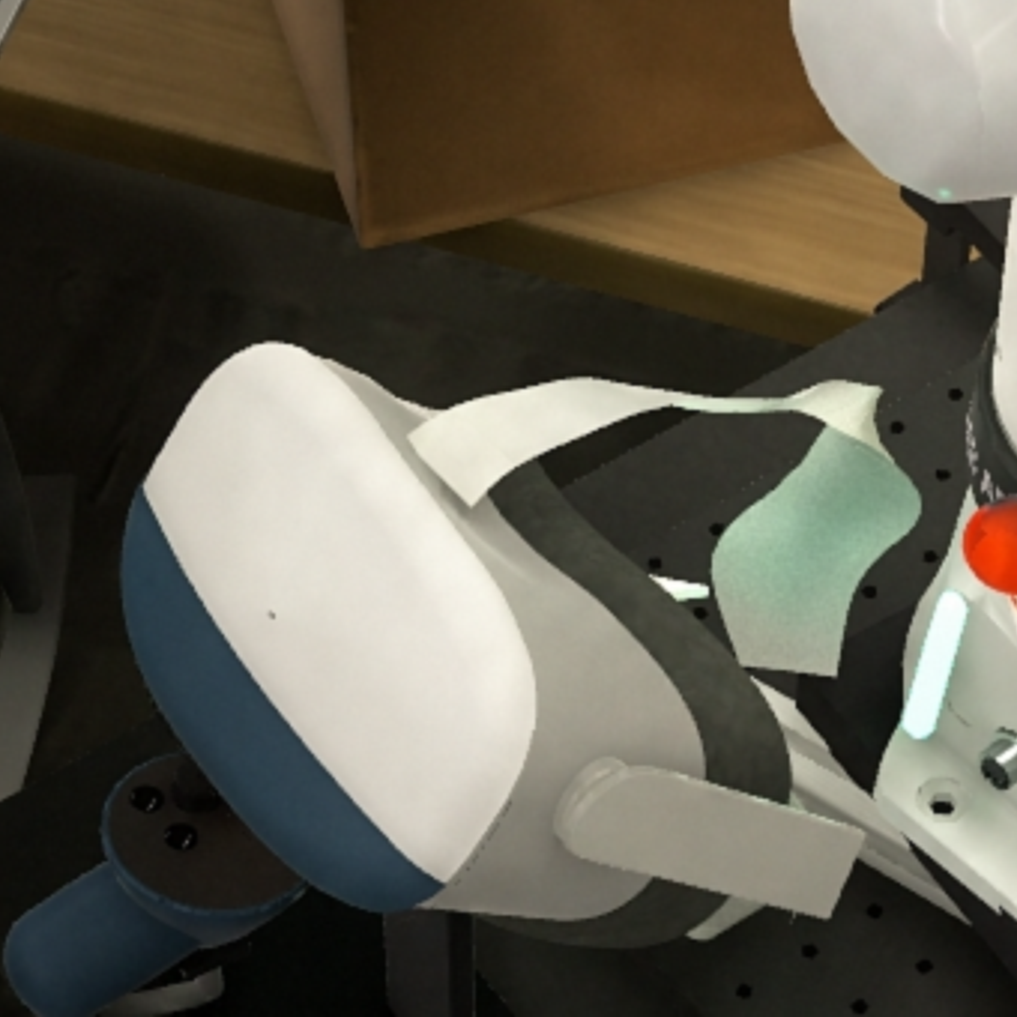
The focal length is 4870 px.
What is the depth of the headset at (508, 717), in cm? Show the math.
Physical size ≈ 15.1 cm
Edge pixels: (495, 924), (530, 386)
Size in pixels = √((530 - 495)² + (924 - 386)²) = 539 px
Distance from the camera = focal length × physical size / size in pixels = 4870 × 15.1 / 539 = 136.4 cm
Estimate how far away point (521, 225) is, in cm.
198.6
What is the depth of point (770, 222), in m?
1.989
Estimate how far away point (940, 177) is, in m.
1.212
